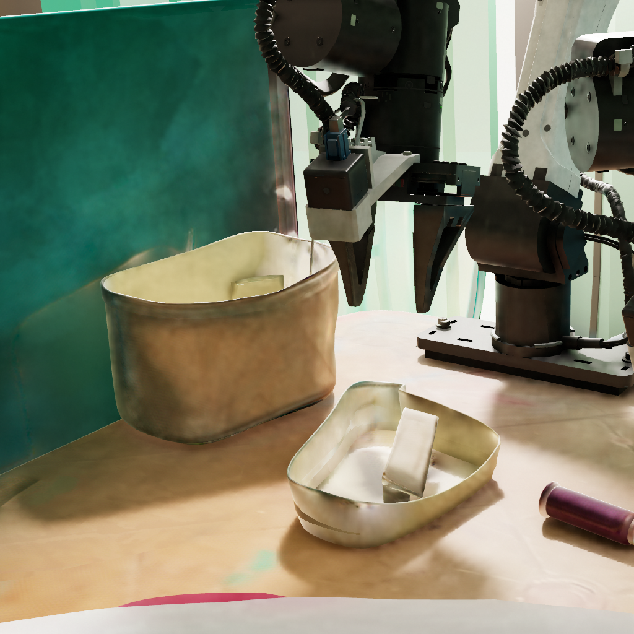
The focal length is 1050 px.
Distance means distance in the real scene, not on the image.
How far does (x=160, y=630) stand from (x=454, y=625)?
12.6 centimetres

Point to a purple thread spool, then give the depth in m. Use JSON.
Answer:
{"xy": [585, 515], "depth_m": 0.623}

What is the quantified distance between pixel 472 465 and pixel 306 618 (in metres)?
0.319

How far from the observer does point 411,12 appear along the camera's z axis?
0.666 metres

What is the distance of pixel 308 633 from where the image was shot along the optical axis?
413 millimetres

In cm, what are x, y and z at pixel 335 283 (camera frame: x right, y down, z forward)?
(1.5, -2.6, 81.7)

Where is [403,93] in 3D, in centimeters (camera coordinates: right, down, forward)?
(5.5, -14.3, 67.3)

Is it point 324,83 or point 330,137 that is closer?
point 330,137

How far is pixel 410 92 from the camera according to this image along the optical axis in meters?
0.673

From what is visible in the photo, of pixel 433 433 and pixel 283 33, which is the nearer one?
pixel 283 33

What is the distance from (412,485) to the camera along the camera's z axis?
2.139 feet

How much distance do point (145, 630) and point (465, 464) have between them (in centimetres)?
37.1

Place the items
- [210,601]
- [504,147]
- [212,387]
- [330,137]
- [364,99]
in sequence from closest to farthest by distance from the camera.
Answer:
[210,601], [504,147], [330,137], [364,99], [212,387]

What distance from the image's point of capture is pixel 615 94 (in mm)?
538

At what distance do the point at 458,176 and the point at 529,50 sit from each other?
9.26 inches

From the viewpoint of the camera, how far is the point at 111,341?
2.616 feet

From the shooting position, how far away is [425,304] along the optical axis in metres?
0.704

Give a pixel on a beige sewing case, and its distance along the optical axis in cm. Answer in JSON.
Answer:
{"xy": [233, 351], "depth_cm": 77.8}

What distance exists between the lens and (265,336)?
0.786 meters
